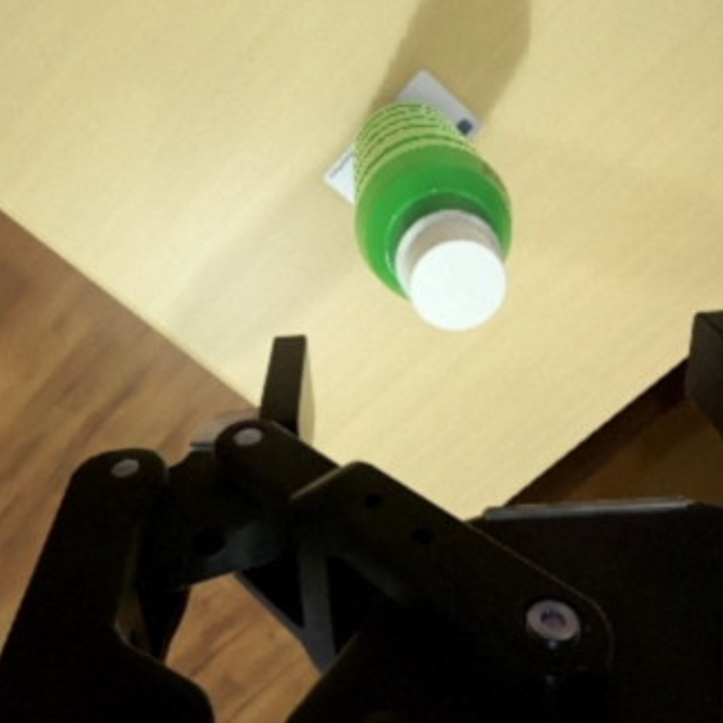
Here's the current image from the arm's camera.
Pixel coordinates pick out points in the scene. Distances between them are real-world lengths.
From point (x=521, y=193) to point (x=576, y=612) it is 37.0 centimetres.
The camera sees point (x=576, y=612) at a depth of 7.5 centimetres.
The estimated distance from point (x=141, y=572) to point (x=288, y=659) is 120.4 centimetres.
In this image, the depth of point (x=514, y=429) is roughly 49.2 centimetres.
distance from point (x=514, y=429) to point (x=195, y=295) is roughly 23.5 centimetres
As far as I can tell, point (x=195, y=295) is 44.2 centimetres from the camera.
Along the depth axis, point (x=288, y=659) lies beyond point (x=141, y=572) by 110.8 centimetres.
